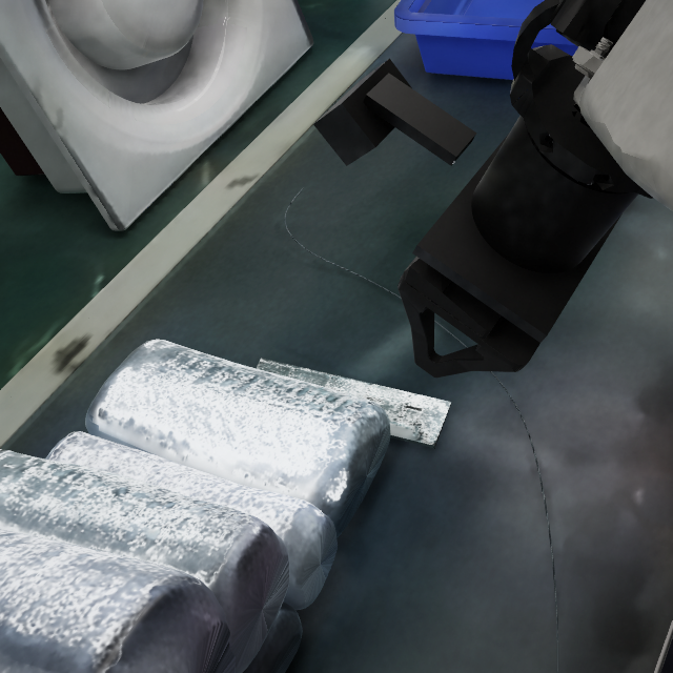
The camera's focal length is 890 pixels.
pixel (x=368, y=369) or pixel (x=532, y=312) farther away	pixel (x=368, y=369)
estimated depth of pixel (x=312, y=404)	50.0 centimeters
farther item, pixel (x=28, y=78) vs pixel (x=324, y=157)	pixel (x=324, y=157)
